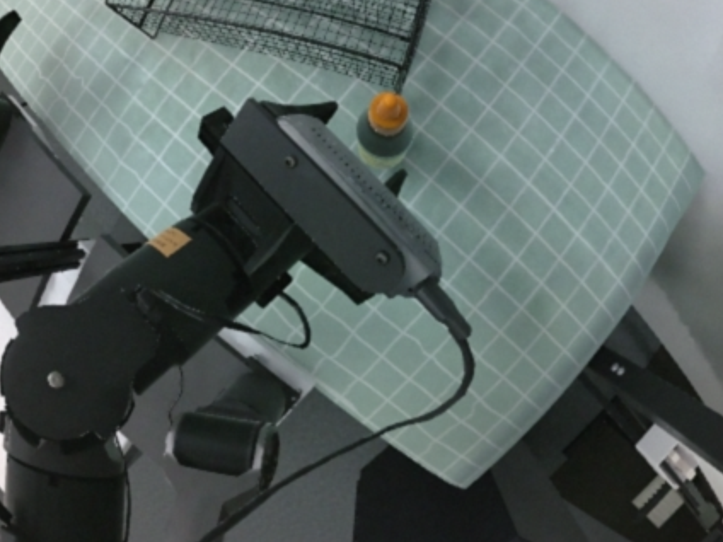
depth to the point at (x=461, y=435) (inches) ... 18.9
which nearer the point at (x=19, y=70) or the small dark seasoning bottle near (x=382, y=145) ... small dark seasoning bottle near (x=382, y=145)
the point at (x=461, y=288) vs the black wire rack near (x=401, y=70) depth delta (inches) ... 5.5
